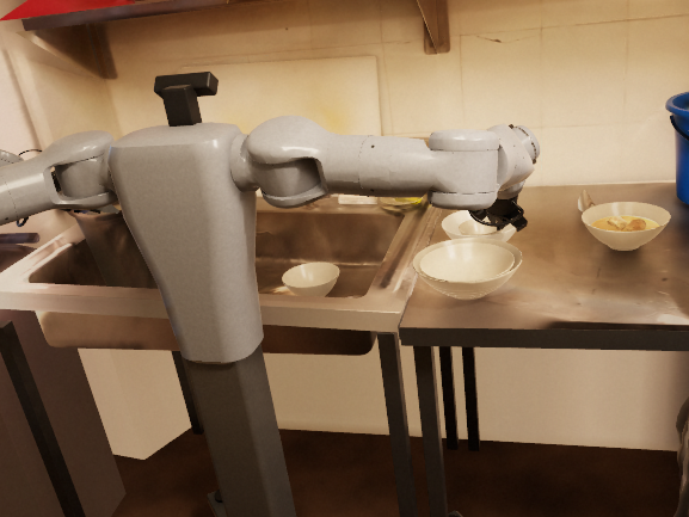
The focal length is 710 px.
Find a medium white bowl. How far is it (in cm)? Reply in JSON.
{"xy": [465, 259], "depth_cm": 146.6}
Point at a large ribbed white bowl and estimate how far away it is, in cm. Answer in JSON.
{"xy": [496, 282], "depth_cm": 131.6}
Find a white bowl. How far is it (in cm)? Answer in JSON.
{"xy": [644, 210], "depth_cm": 154.4}
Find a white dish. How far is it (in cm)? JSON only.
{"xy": [321, 275], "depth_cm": 186.9}
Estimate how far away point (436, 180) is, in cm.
101.1
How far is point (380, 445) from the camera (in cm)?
240.6
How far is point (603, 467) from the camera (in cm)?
217.4
